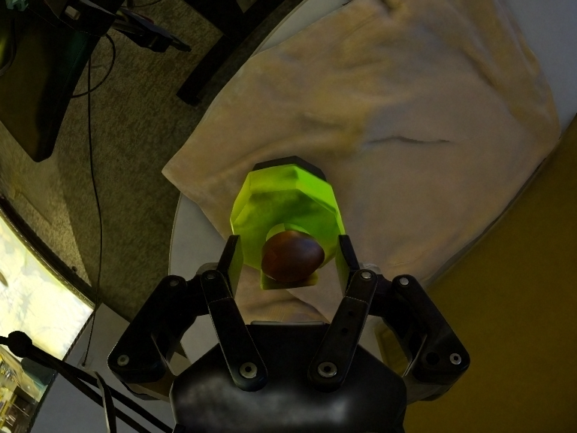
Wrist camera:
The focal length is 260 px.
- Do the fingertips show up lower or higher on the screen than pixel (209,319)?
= Higher
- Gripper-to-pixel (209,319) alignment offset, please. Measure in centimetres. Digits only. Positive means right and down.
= -10.9, +18.0
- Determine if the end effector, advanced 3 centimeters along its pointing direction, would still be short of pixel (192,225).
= Yes
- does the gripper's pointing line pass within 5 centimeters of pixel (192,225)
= No
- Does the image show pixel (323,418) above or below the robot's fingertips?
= Below
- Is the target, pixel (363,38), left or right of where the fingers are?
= right
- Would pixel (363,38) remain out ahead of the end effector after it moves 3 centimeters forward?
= Yes
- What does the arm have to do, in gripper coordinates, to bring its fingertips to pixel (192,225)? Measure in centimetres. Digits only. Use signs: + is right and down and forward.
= -9.9, +3.2, +7.9
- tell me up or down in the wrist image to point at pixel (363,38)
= up
